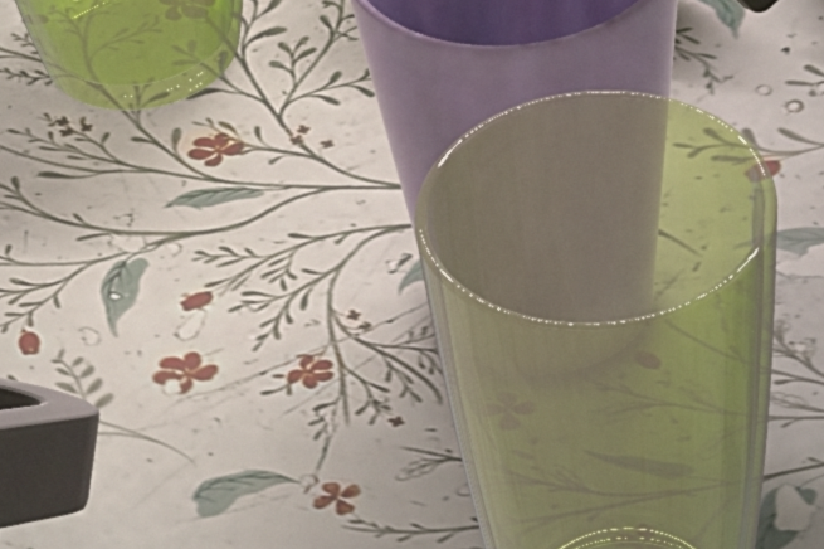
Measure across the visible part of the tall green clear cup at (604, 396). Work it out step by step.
True size ≈ 7.6 cm
Opposite edges: (448, 396), (769, 396)
Size in pixels = 769 − 448 = 321 px
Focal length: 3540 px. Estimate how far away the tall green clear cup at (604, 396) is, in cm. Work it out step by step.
Depth = focal length × true size / size in pixels = 3540 × 7.6 / 321 = 83.8 cm
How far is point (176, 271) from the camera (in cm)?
102.9
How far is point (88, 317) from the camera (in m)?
1.018
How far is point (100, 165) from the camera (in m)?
1.070
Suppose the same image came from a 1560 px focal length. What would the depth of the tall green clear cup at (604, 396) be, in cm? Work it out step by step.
Depth = focal length × true size / size in pixels = 1560 × 7.6 / 321 = 36.9 cm
